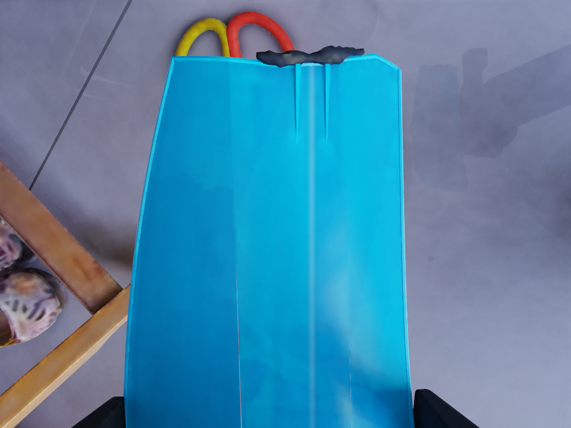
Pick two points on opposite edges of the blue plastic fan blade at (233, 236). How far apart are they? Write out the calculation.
True size ~ 5.7 cm
Edge pixels: (136, 236), (404, 236)
Apparent size = 404 - 136 = 268 px
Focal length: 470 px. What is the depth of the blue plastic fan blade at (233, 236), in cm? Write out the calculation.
Depth = focal length * true size / apparent size = 470 * 5.7 / 268 = 10.0 cm
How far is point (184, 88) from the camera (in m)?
0.094
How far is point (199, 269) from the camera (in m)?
0.092
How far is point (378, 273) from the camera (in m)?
0.097
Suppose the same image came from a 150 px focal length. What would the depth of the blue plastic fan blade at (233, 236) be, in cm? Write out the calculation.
Depth = focal length * true size / apparent size = 150 * 5.7 / 268 = 3.2 cm
